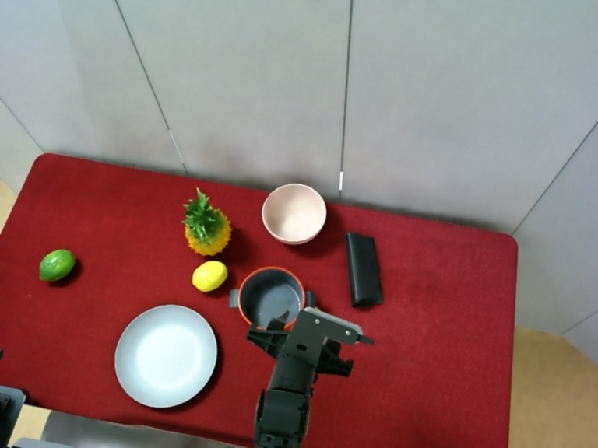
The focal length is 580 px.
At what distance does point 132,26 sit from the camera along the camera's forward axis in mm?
1017

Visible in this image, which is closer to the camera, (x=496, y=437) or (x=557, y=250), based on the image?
(x=496, y=437)

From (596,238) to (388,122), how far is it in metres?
0.615

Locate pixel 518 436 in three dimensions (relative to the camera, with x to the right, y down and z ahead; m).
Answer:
(0.715, 0.692, 1.872)

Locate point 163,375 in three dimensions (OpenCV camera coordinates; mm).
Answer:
(-290, 325, 1236)

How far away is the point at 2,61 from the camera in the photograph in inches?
47.10

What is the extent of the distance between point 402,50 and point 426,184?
427 mm

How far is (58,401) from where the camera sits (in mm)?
1231

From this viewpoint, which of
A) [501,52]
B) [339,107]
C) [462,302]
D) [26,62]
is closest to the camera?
[501,52]

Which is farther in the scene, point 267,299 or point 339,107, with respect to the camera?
point 267,299

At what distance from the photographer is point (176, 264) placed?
135.5cm

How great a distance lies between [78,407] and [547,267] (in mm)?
1211

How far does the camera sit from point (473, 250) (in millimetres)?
1348

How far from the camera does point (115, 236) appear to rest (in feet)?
4.563

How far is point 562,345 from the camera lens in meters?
1.991

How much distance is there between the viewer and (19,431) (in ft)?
6.319

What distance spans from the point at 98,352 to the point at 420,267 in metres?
0.750
